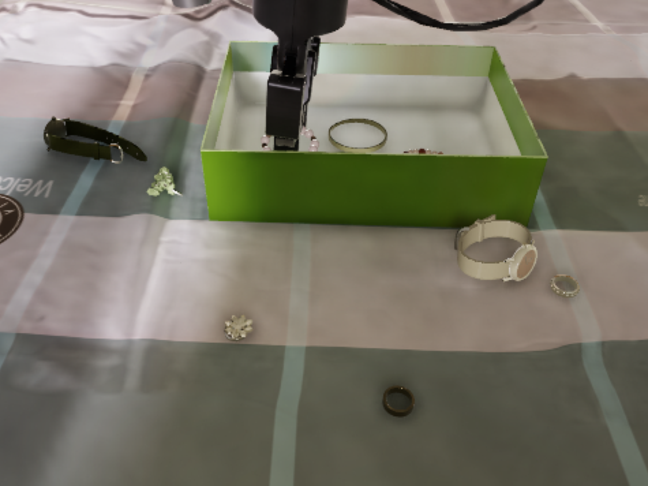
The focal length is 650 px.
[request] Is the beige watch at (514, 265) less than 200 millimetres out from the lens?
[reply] No.
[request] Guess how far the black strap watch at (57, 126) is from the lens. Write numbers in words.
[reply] Six hundred twenty-five millimetres.
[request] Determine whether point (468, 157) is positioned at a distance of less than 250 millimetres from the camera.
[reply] No.
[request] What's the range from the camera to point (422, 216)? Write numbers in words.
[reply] Five hundred sixty millimetres.
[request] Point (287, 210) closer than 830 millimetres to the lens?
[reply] Yes.
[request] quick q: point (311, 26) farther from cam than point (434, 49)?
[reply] No.
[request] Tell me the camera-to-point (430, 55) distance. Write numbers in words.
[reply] Six hundred seventy-five millimetres.
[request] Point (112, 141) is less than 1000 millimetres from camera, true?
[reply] Yes.
